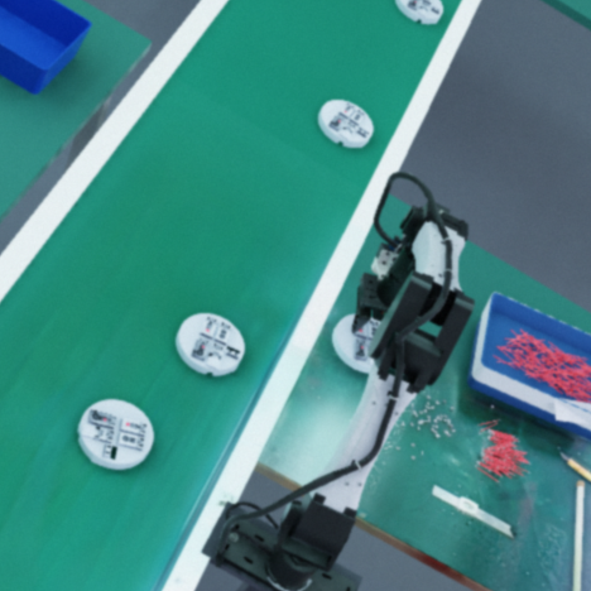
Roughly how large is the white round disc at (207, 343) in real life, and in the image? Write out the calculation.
Physical size ≈ 10.5 cm
Edges: (179, 329), (240, 360)
Apparent size = √((240 - 179)² + (360 - 329)²) = 68 px
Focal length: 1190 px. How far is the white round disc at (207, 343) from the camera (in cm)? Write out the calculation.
Distance from the camera = focal length × physical size / apparent size = 1190 × 10.5 / 68 = 183.8 cm
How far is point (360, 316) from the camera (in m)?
1.83
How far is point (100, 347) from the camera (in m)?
1.77
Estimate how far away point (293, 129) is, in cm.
218.3
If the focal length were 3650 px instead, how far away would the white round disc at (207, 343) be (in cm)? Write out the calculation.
Distance from the camera = focal length × physical size / apparent size = 3650 × 10.5 / 68 = 563.6 cm
